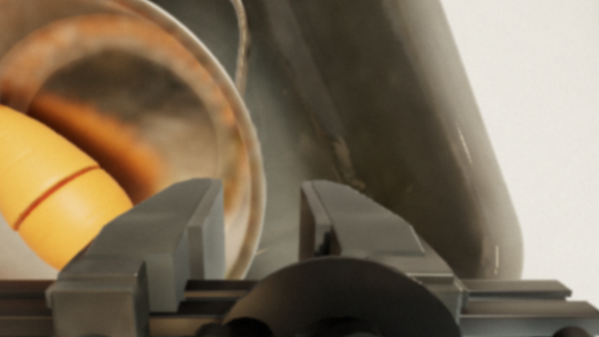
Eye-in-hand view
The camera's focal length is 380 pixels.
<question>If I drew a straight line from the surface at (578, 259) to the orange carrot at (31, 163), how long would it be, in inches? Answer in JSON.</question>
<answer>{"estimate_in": 6.9}</answer>
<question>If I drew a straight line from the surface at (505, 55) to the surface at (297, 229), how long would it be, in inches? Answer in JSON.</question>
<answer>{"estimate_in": 4.1}</answer>
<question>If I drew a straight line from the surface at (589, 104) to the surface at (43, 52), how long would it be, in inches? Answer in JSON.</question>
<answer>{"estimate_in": 7.2}</answer>
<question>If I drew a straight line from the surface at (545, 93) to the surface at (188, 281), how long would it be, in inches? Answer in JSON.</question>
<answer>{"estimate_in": 4.0}</answer>
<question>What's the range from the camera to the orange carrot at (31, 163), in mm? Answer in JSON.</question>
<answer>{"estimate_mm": 123}</answer>
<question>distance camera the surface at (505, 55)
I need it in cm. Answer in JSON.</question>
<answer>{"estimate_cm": 10.4}</answer>
